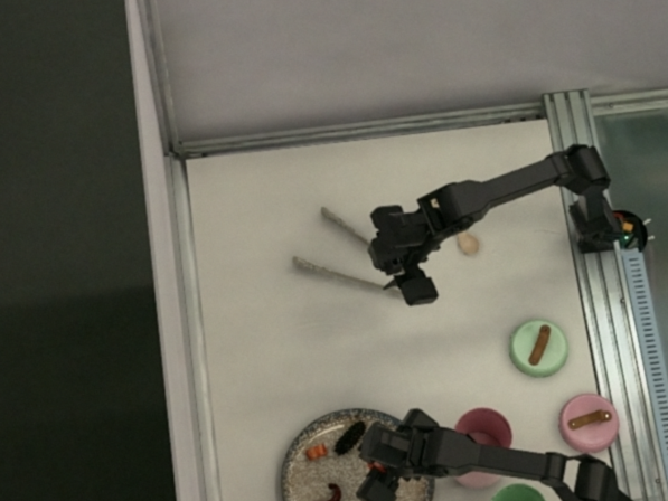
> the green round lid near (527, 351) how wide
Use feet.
0.4 feet
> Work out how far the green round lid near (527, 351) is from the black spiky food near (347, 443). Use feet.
1.2 feet
